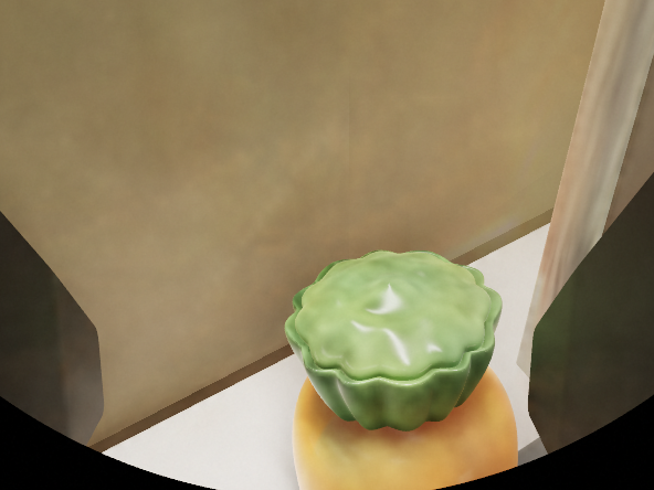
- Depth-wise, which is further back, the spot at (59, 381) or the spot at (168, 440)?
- the spot at (168, 440)
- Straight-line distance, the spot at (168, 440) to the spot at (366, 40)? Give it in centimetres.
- 8.4cm
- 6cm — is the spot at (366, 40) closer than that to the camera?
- no
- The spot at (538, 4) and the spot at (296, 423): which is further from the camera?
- the spot at (538, 4)
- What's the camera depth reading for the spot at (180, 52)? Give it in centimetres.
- 11.7cm
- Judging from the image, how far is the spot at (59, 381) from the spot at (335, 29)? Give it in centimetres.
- 7.2cm
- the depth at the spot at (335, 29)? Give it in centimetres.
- 13.1cm
